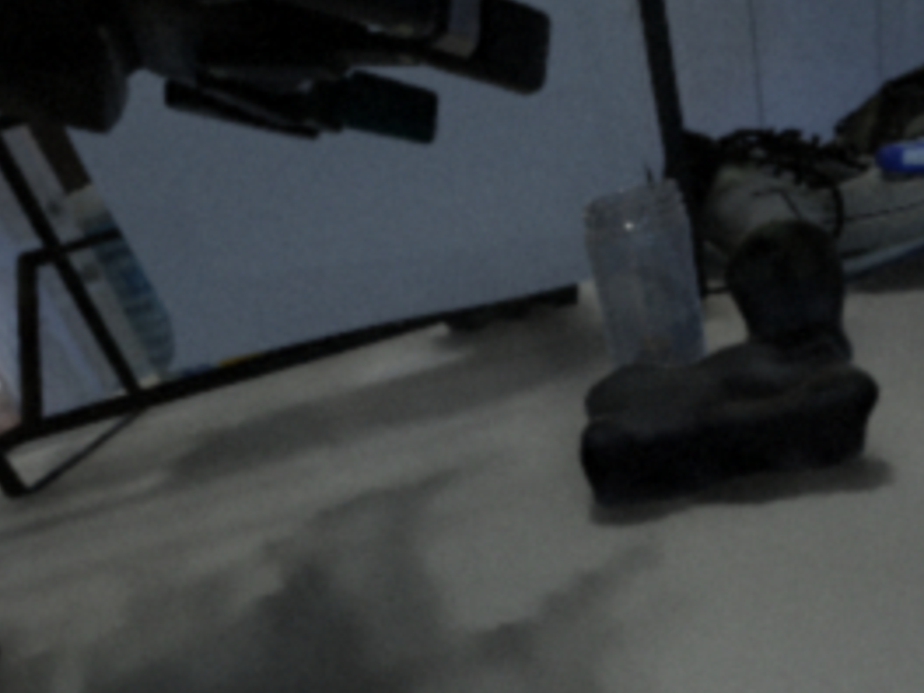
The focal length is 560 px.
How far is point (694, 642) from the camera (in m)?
0.150
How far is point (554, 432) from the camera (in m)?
0.281
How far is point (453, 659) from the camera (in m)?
0.167
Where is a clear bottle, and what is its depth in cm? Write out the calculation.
Pixel: (652, 215)
Opposite edges: (595, 284), (696, 270)
Size in the image = sqrt((696 - 595)^2 + (284 - 270)^2) = 102 px
True size: about 4.5 cm
Depth = focal length * true size / size in the image = 560 * 4.5 / 102 = 24.7 cm
